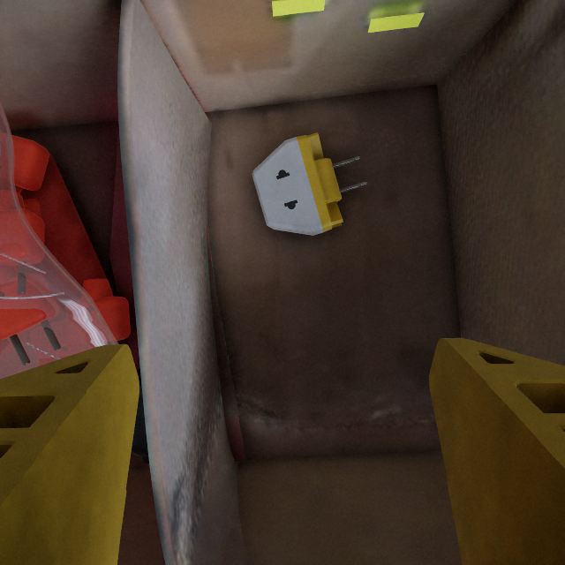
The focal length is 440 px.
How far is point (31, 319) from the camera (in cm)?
24.1
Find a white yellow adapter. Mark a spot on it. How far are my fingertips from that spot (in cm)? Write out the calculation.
Where the fingertips would meet: at (285, 354), depth: about 9.4 cm
White yellow adapter: at (294, 171), depth: about 26.4 cm
Ahead = object depth - fingertip depth = 26.4 - 9.4 = 17.0 cm
Right of the fingertips: about 0.6 cm
Down from the fingertips: about -8.1 cm
Straight-line distance = sqrt(ahead^2 + right^2 + down^2) = sqrt(17.0^2 + 0.6^2 + (-8.1)^2) = 18.8 cm
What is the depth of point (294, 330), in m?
0.303
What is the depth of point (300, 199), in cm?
26.4
